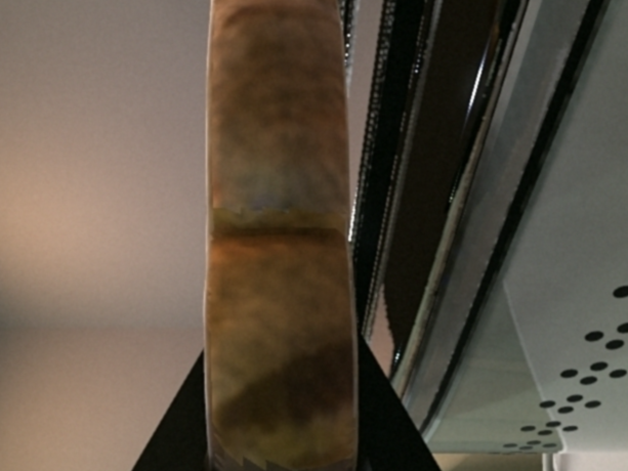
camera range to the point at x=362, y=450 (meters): 0.097
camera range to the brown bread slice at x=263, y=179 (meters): 0.092
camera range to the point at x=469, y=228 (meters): 0.115
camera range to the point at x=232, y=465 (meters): 0.089
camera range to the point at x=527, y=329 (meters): 0.137
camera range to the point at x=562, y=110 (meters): 0.097
